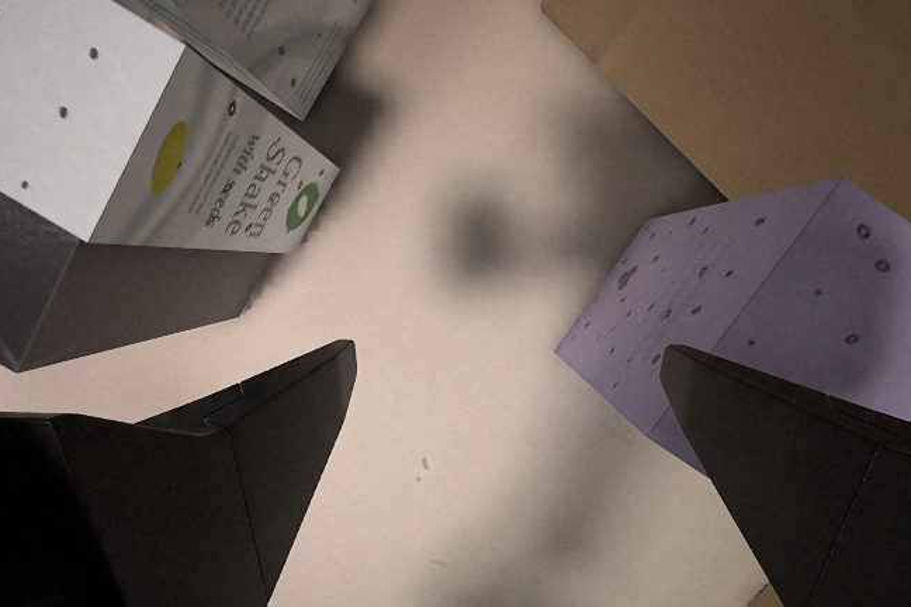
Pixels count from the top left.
**In the wrist-mounted camera's picture, how far above or below the tool's aim does pixel (x=440, y=536) appear, in metres? Roughly is fine.**
0.22m down

**Is pixel (x=363, y=457) left or right of the robot hand?**
left

**For the fingertips to meet pixel (x=672, y=170), what sideways, vertical and forward/back shift is required, in metres? Roughly is fine.**
0.13m right, 0.04m up, 0.20m forward

